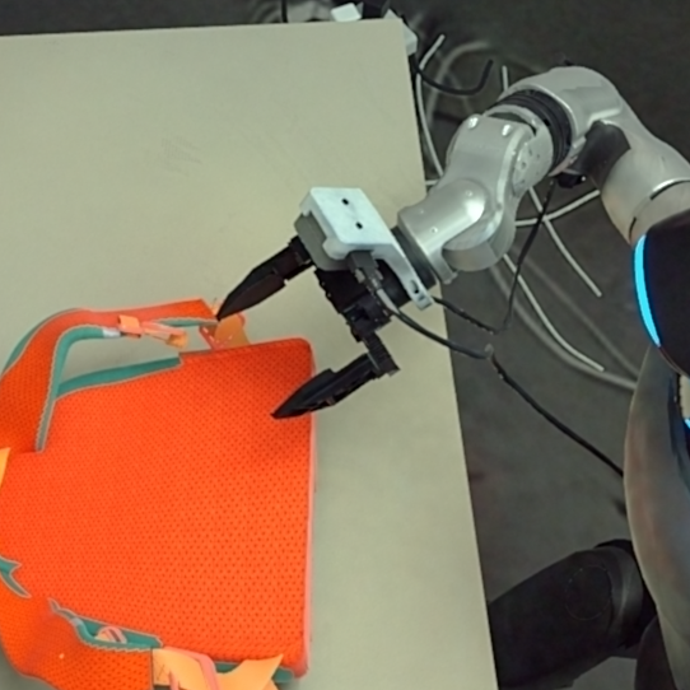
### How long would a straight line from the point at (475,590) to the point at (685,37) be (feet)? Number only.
5.0

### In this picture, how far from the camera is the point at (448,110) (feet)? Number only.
9.0

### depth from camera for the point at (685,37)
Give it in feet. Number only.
9.3

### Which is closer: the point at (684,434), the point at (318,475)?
point at (684,434)

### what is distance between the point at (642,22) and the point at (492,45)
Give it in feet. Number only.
0.7

